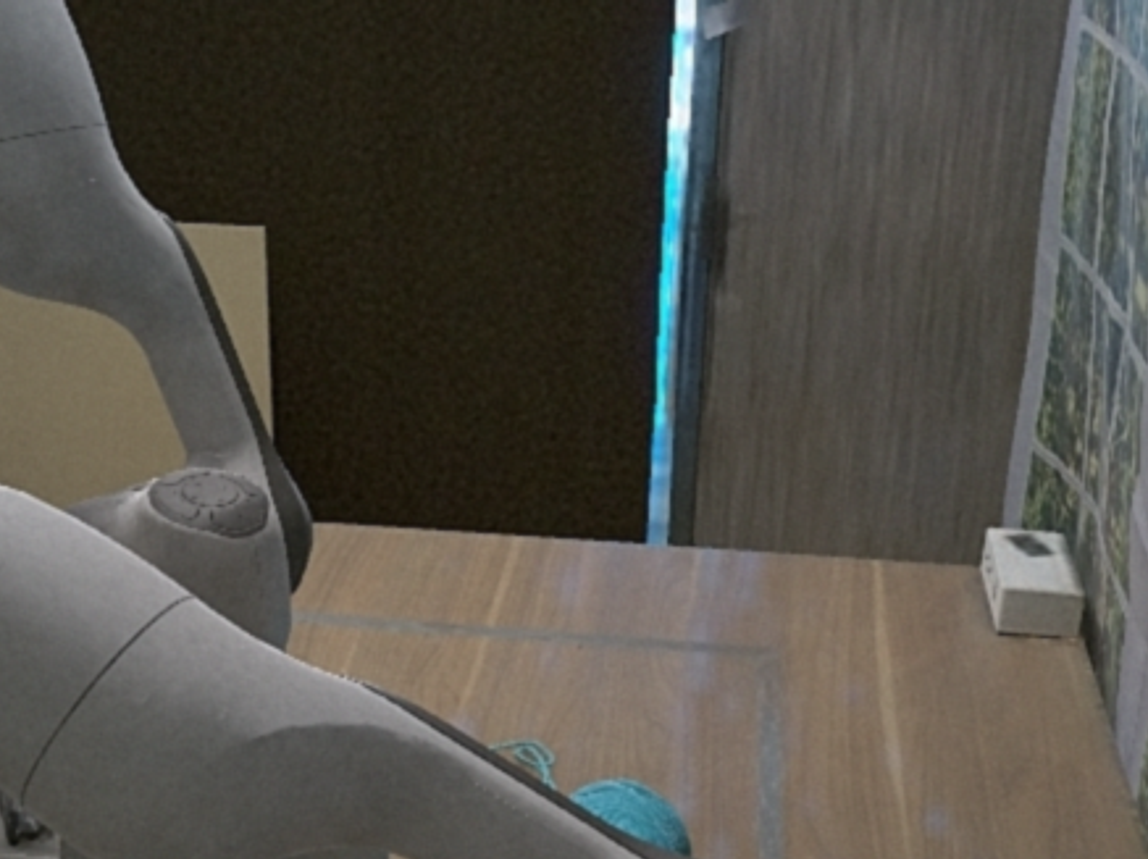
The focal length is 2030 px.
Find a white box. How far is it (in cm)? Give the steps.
Pixel: (1031, 576)
Edge pixels: (985, 583), (1081, 583)
Apparent size = 1081 − 985 = 96 px
True size ≈ 9.1 cm
Depth = focal length × true size ÷ apparent size = 2030 × 9.1 ÷ 96 = 192.4 cm
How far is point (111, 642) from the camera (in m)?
0.79
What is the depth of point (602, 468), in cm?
321.4
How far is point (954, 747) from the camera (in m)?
1.60
